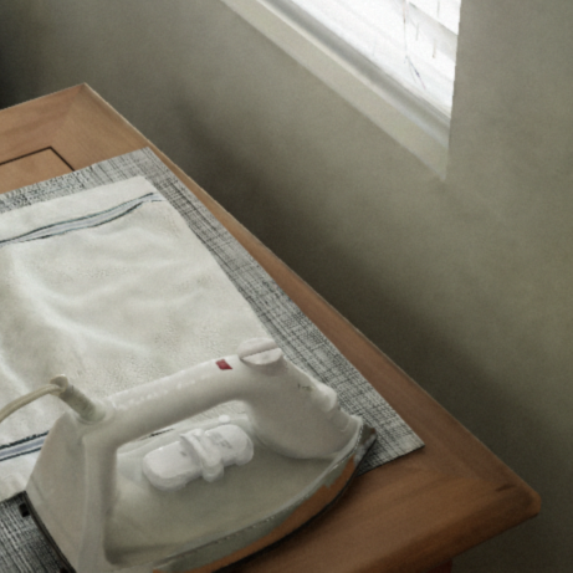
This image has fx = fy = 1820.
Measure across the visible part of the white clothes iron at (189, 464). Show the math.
Real size: about 25.5 cm
Endpoints: (22, 495), (375, 430)
Size in pixels = sqrt((375 - 22)^2 + (495 - 430)^2) = 359 px
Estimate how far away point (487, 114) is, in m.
1.315
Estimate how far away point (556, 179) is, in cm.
127.0
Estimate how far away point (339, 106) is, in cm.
149.3
